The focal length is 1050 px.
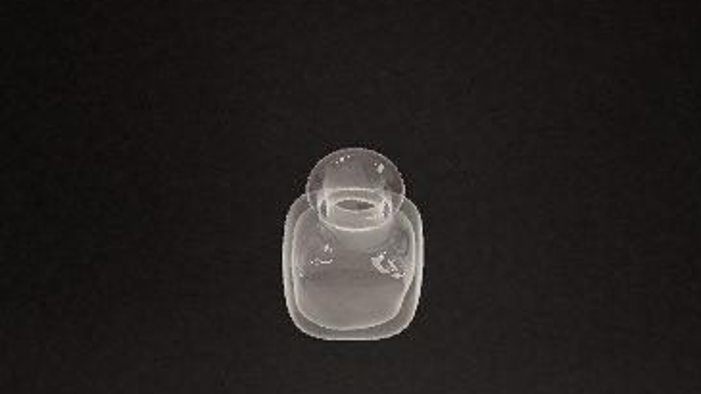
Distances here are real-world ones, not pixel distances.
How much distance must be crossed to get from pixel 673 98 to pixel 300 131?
41 mm

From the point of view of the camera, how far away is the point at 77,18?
0.340 ft

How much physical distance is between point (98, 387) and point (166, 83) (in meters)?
0.074

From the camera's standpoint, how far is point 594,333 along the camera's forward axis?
153mm

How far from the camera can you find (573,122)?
11.5cm

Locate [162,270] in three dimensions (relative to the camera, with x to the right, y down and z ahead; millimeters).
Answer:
(-25, 10, 140)

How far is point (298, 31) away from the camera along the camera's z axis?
10.5 cm

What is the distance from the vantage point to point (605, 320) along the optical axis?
150mm

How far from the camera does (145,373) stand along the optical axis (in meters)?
0.164

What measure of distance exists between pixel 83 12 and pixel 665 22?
57mm

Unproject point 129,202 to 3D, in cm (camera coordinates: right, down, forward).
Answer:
(-2.7, 0.1, 12.8)

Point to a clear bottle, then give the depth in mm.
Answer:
[377,243], 116 mm

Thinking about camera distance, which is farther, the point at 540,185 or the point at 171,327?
the point at 171,327

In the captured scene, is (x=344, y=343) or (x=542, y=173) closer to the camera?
(x=542, y=173)

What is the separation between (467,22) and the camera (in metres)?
0.103

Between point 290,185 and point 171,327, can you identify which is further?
point 171,327

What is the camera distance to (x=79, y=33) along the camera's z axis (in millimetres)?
105

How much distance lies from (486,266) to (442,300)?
0.41 inches
